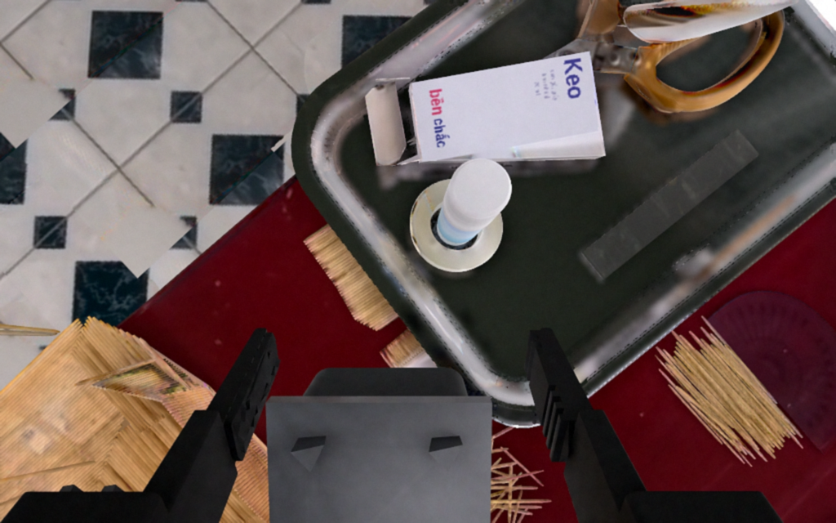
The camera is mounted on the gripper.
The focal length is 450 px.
Estimate how far from the lens the toothpick located at column 731, row 407 is. (Unit: m) Number only.
=> 0.245
What size is the clear plastic ruler along its longest edge? (Unit: m) Number only.
=> 0.115
The clear plastic ruler width? (Unit: m) Number only.
=> 0.019
